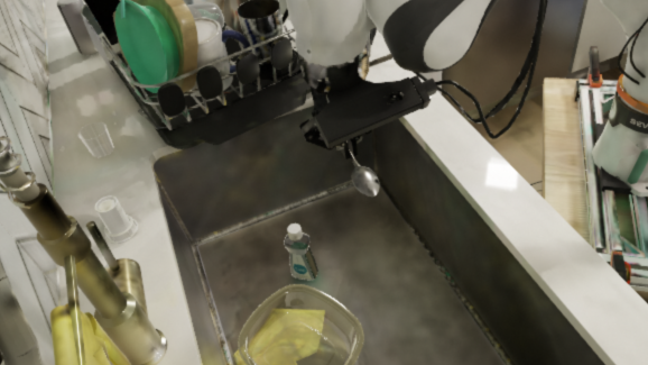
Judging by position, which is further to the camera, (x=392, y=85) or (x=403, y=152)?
(x=403, y=152)

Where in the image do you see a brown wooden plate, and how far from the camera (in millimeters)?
[155,17], 787 millimeters

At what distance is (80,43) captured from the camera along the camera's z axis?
112.0 centimetres

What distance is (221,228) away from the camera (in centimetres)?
106.6

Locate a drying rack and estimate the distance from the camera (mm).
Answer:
[166, 110], 801 mm

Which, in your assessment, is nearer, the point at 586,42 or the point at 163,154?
the point at 163,154

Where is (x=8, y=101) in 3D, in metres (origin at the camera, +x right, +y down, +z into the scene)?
(-0.456, -0.117, 0.812)

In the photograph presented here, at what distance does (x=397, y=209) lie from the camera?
1.059m

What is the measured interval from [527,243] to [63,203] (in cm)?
67.0

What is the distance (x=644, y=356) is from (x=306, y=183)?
2.167ft

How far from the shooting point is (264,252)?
1.029 metres

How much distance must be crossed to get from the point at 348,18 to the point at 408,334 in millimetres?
521

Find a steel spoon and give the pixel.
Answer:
[364, 178]

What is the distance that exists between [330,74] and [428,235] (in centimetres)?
42.6

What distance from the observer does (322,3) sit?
56.6 centimetres

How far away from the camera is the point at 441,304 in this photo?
90.1cm

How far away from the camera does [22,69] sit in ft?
3.127

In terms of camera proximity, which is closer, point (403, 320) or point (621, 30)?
point (403, 320)

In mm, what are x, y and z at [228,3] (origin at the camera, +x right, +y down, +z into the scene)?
(-168, -315, 967)

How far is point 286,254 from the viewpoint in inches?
40.12

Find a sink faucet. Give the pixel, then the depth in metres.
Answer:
(64,237), 0.479 metres

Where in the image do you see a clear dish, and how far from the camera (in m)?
[312, 338], 0.877 m
